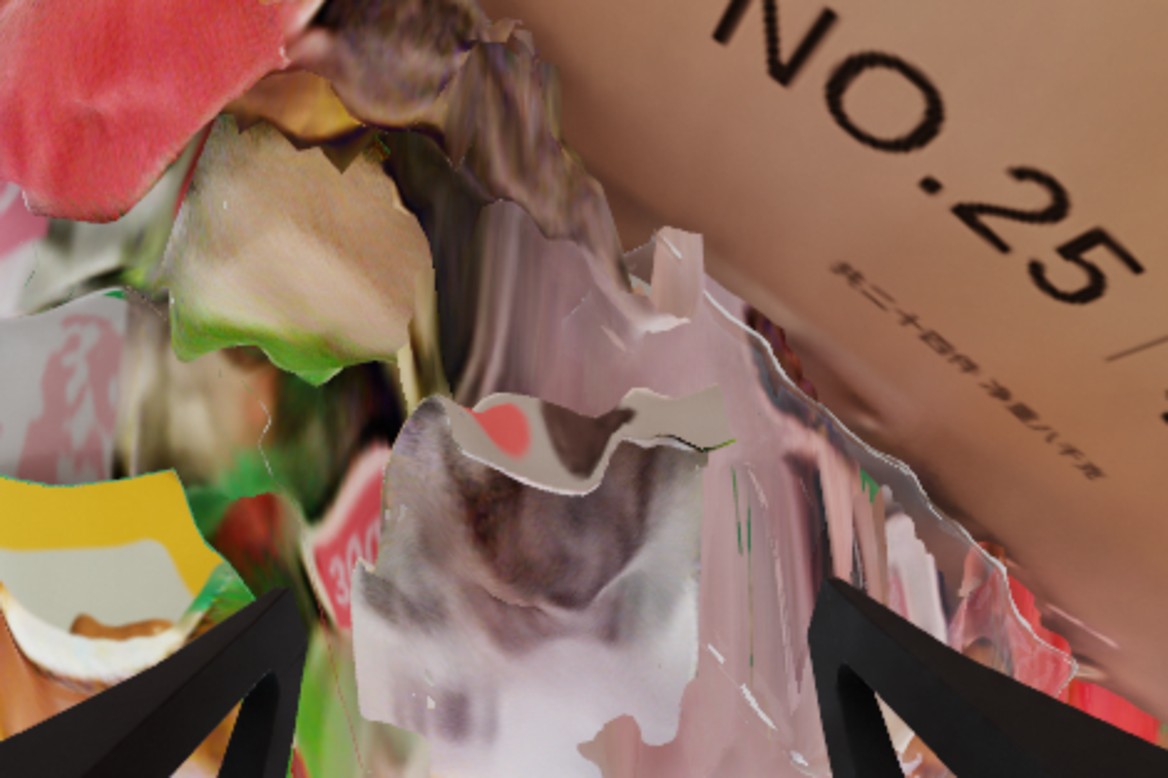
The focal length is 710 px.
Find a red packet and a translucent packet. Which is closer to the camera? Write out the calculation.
Red packet: pixel (98, 70), depth ≈ 10.7 cm
Translucent packet: pixel (470, 652), depth ≈ 14.6 cm
Compare the depths: 10.7 < 14.6
Closer: red packet
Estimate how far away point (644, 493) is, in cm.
14.2
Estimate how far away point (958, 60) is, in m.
0.10
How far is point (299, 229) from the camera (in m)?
0.14
